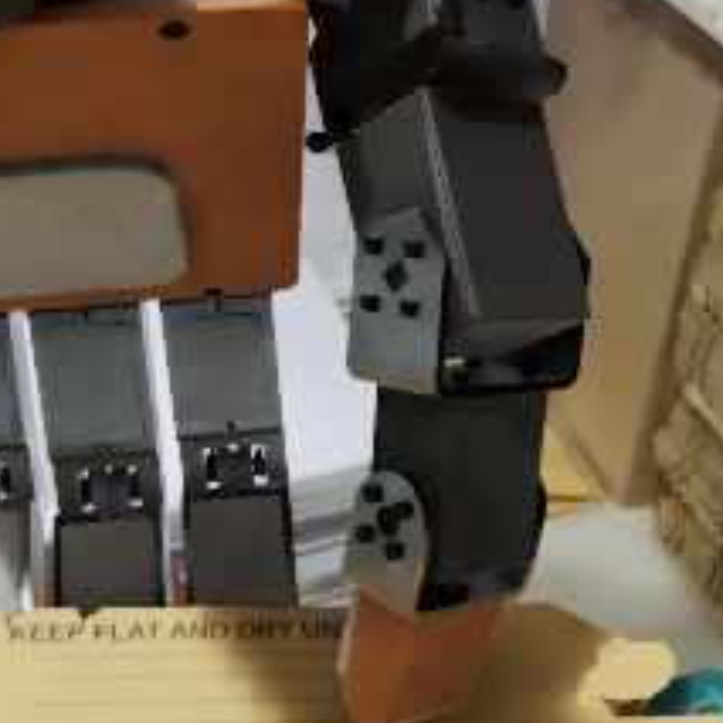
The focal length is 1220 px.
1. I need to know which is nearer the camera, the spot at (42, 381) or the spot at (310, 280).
The spot at (42, 381)
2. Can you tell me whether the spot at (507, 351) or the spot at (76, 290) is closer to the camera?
The spot at (507, 351)
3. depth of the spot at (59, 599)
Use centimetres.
33.0 cm
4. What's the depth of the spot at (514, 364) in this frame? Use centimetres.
25.7 cm
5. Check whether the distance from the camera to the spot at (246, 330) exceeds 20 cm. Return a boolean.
True
